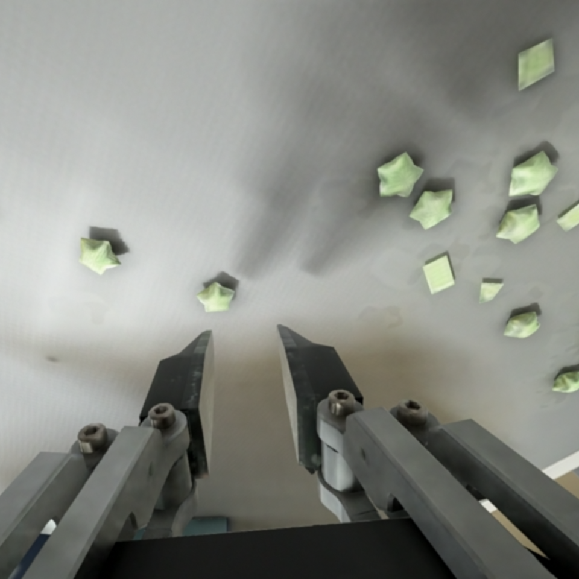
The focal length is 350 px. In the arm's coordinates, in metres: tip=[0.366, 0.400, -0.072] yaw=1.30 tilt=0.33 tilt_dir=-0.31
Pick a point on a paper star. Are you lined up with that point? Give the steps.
Paper star: at (569, 385)
Spot straight below the gripper: (242, 300)
Error right in the image ≈ 0.176 m
Error up in the image ≈ -0.069 m
Image right, in the arm's axes = (cos(yaw), sin(yaw)) = (cos(1.30), sin(1.30)) = (0.267, 0.964)
Image up, in the arm's axes = (-sin(yaw), cos(yaw)) = (-0.964, 0.267)
Move = error right · image right + error up · image up = 0.176 · (0.267, 0.964) + (-0.069) · (-0.964, 0.267) = (0.114, 0.151) m
Target = tip + move = (0.366, 0.400) + (0.114, 0.151) = (0.480, 0.551) m
Length of the move = √(0.114² + 0.151²) = 0.189 m
Lined up (within 0.02 m)? 0.189 ≥ 0.02, so no
